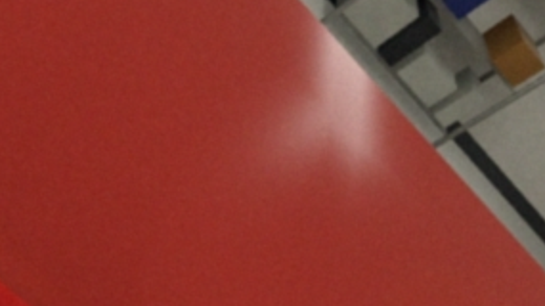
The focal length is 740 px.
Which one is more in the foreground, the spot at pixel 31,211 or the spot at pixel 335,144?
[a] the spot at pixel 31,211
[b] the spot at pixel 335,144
[a]
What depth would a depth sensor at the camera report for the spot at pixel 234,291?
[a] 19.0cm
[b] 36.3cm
[a]
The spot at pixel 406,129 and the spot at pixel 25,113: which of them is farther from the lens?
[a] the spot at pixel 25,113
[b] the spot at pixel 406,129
[b]
